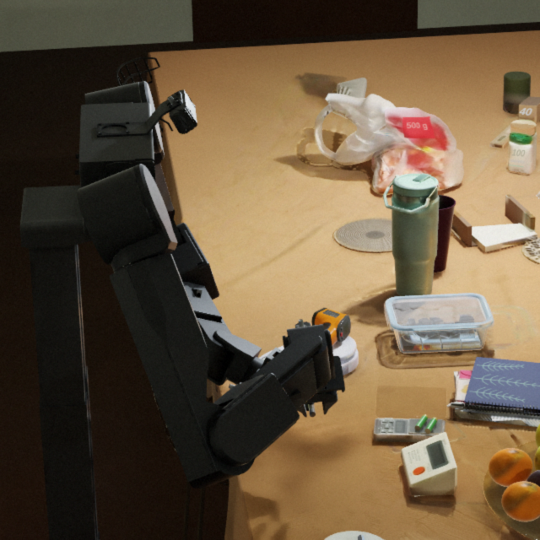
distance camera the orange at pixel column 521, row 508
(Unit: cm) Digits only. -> 316
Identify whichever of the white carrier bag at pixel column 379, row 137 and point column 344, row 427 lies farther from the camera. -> white carrier bag at pixel column 379, row 137
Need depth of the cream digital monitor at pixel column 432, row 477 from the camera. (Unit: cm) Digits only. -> 327
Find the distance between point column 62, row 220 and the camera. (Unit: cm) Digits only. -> 309
